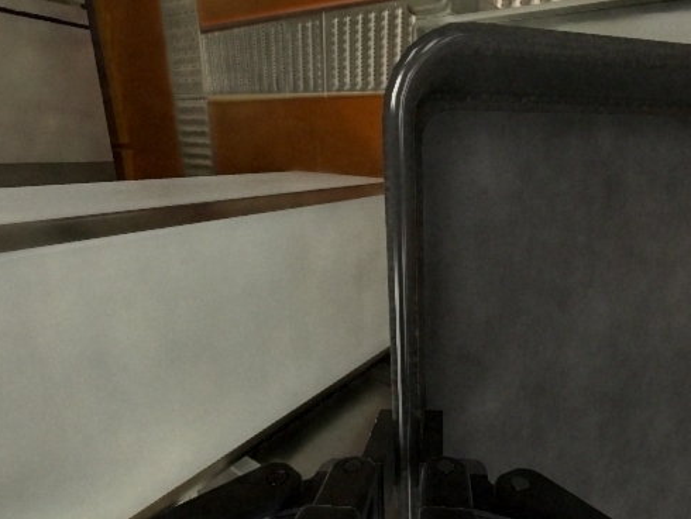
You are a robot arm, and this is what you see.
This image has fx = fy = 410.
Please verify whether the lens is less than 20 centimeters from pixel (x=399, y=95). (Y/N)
Y
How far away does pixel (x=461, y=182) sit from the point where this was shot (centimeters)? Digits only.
13.9
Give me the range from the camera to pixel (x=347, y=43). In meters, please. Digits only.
1.554
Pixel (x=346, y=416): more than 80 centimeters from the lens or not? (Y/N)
Y
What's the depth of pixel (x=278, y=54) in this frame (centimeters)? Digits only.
179.2
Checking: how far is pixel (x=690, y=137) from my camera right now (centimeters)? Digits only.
15.0
